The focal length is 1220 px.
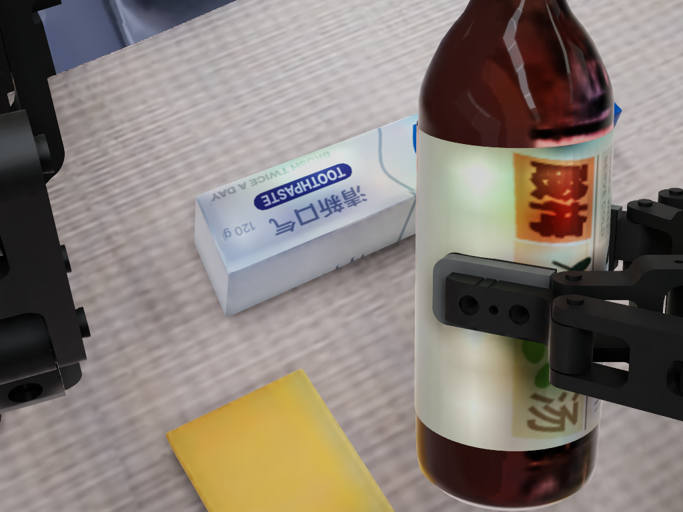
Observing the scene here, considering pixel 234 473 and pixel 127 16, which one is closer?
pixel 234 473

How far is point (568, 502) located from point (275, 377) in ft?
0.485

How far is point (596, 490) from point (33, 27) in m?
0.423

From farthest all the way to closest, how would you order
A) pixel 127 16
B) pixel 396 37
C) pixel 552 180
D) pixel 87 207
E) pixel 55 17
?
pixel 55 17, pixel 127 16, pixel 396 37, pixel 87 207, pixel 552 180

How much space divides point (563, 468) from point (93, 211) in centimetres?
32.6

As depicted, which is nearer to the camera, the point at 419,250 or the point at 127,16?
the point at 419,250

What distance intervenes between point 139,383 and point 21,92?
1.322 feet

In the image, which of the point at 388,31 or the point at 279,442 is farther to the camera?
the point at 388,31

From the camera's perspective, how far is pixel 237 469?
52.5 cm

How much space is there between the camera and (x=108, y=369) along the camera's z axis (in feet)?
1.920

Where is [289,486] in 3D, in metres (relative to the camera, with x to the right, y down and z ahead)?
(-0.022, 0.098, 0.520)

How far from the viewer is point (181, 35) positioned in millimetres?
714

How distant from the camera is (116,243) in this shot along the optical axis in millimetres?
628

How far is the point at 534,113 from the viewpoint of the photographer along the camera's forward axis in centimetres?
35.8

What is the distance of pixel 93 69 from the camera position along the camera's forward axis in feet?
2.289

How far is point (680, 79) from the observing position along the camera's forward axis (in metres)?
0.697

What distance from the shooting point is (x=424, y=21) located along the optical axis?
2.369ft

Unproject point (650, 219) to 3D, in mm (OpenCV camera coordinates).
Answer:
(104, -12, 410)

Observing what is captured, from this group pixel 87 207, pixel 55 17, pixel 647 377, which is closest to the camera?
pixel 647 377

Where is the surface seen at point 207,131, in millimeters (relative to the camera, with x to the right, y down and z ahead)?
(-74, -68, 672)

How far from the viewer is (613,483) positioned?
553 millimetres

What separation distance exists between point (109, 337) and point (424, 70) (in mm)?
241

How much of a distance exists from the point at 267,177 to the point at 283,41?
5.42 inches
